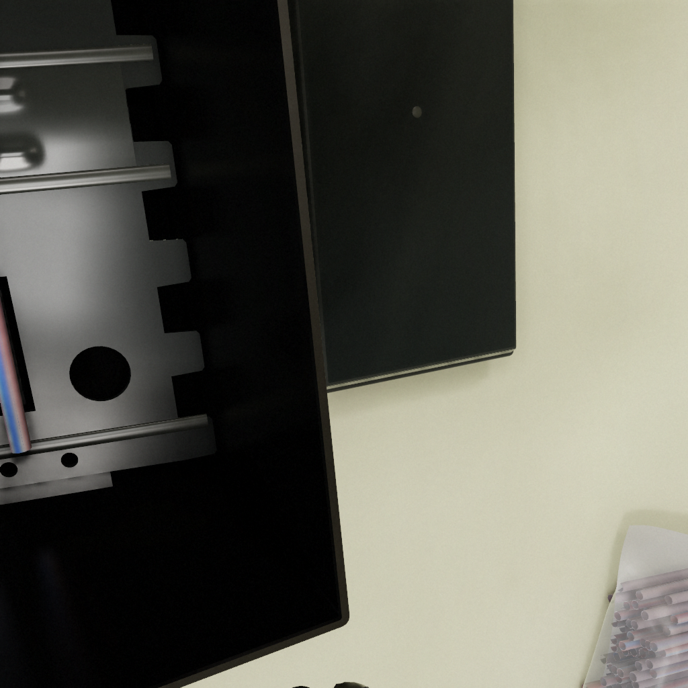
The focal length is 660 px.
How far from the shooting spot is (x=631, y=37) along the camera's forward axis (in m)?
0.349

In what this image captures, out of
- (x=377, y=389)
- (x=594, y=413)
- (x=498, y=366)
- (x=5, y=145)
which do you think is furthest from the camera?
(x=594, y=413)

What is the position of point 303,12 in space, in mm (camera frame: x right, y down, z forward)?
(-15, -123, 247)

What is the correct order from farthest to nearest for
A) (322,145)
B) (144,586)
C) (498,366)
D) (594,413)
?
(594,413), (498,366), (322,145), (144,586)

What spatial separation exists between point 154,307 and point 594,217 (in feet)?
0.844

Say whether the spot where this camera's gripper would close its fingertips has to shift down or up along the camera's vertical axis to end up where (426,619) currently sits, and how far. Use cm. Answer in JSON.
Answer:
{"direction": "down", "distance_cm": 10.1}

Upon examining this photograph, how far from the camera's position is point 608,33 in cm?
34.2

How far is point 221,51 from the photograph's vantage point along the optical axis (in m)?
0.144

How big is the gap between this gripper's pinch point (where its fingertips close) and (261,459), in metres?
0.091

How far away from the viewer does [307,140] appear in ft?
0.842

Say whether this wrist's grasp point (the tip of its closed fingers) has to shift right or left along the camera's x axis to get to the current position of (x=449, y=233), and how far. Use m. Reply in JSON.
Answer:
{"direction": "right", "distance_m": 0.049}

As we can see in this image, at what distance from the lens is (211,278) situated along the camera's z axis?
187 mm

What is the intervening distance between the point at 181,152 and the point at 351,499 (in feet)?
0.654

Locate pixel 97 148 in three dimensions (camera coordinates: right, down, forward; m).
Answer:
(-0.070, -0.056, 0.190)

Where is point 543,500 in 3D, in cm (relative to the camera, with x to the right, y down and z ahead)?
(11.6, 9.1, 38.6)

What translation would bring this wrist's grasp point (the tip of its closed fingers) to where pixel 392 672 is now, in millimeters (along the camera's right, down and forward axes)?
(29, 128, 272)

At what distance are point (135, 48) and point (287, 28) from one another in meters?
0.089

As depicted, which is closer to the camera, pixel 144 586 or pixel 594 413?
pixel 144 586

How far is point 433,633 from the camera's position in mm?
370

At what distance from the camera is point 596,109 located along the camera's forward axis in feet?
1.143

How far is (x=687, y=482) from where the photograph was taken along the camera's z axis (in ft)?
1.431

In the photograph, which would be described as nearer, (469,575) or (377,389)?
(377,389)

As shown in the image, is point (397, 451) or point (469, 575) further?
point (469, 575)

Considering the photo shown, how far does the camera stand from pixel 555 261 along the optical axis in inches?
14.02

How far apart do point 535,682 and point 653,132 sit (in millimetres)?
334

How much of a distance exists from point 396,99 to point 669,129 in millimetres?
192

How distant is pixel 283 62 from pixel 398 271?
6.73 inches
